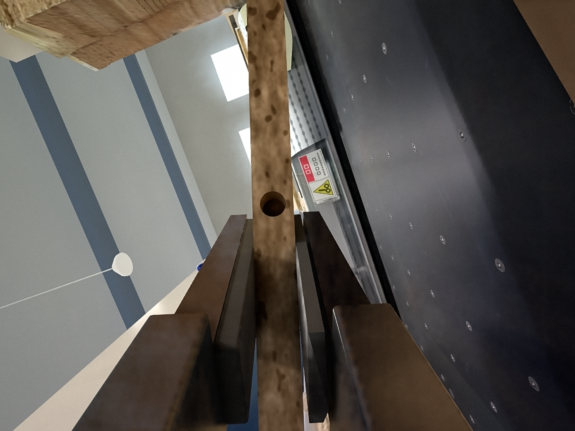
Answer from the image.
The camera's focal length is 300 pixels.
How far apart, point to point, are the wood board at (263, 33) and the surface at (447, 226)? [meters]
Around 0.224 meters
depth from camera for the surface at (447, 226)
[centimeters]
Around 23.9 centimeters
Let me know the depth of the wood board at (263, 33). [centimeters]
Around 6.5 centimeters
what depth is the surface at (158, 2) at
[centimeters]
Around 44.8 centimeters
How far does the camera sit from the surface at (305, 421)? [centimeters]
Around 54.5 centimeters
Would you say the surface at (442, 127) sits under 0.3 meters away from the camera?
Yes
